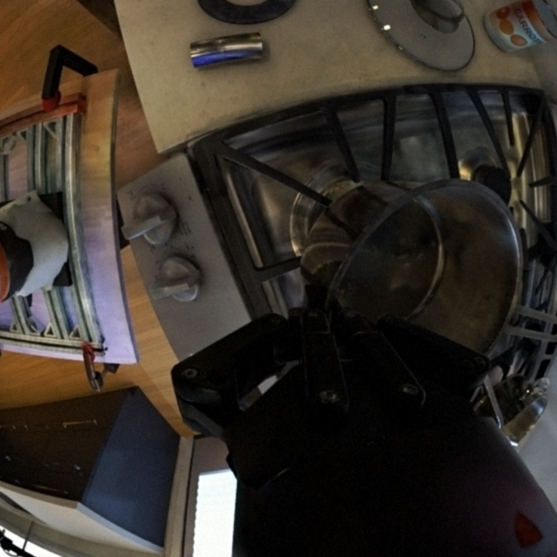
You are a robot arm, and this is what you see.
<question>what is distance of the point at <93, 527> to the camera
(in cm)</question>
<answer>67.3 centimetres</answer>
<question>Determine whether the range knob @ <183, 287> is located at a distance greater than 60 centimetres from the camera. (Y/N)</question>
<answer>N</answer>
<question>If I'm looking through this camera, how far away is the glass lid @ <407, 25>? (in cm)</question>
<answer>19.5 centimetres</answer>
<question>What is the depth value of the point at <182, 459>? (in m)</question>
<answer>1.503 metres</answer>
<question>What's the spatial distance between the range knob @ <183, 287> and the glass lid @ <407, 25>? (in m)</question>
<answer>0.394 metres</answer>
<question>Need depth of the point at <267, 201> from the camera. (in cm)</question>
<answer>31.1 centimetres</answer>
